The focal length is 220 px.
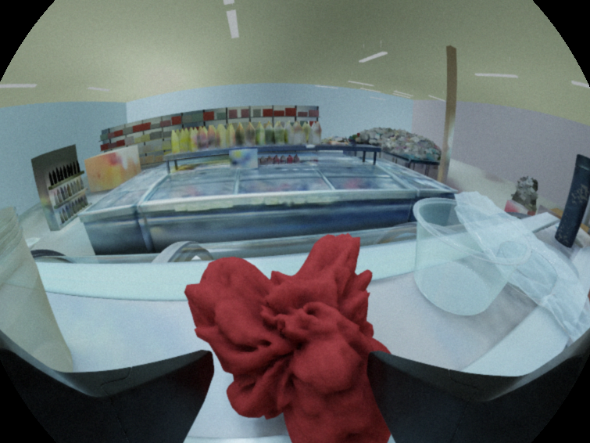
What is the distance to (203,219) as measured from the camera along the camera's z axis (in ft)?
5.51

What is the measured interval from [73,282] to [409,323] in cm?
40.0

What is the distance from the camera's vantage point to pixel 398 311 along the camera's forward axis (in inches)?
7.31

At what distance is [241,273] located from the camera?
104 millimetres

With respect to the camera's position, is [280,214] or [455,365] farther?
[280,214]

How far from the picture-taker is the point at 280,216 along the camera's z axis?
5.882ft

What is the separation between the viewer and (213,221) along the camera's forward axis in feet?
5.59

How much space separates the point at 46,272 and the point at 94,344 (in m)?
0.22

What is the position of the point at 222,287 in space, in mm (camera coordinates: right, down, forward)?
(-35, 32, 101)

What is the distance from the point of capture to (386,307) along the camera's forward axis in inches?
7.51

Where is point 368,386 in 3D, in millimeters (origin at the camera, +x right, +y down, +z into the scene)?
(29, 64, 68)

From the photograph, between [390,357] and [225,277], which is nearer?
[390,357]

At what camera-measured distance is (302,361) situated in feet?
0.25

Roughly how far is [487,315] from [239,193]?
67.18 inches

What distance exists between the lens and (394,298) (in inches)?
7.92

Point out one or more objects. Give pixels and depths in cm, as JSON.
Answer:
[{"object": "red cloth", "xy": [302, 329], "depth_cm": 8.4}, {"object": "clear plastic tub", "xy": [459, 251], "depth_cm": 14.6}]

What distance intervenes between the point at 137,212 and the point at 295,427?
194.0cm

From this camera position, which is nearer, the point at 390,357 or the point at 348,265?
the point at 390,357
